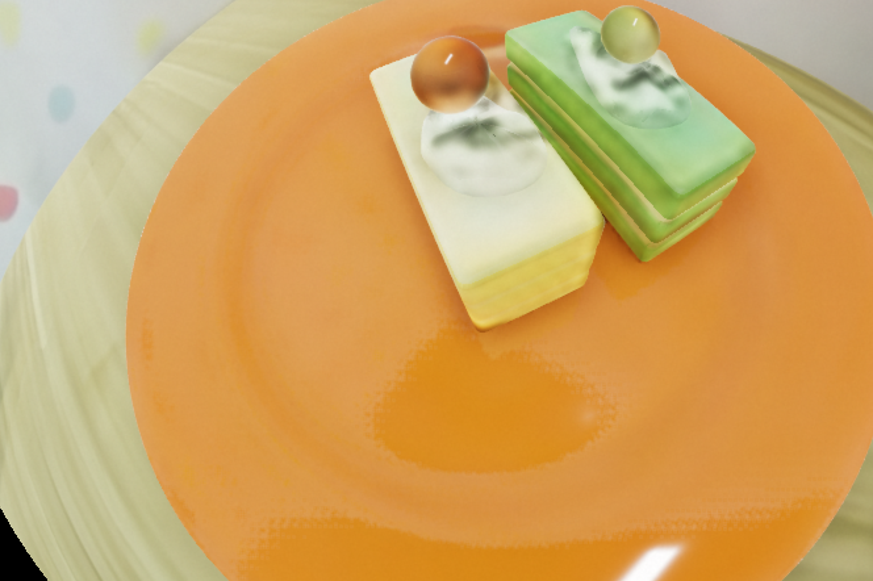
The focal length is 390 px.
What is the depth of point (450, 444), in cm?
7.1
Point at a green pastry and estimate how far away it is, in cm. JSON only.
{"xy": [640, 172], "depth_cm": 7.1}
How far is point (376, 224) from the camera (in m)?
0.099
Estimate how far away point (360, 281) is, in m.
0.091
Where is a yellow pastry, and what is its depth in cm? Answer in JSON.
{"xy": [472, 137], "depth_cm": 6.6}
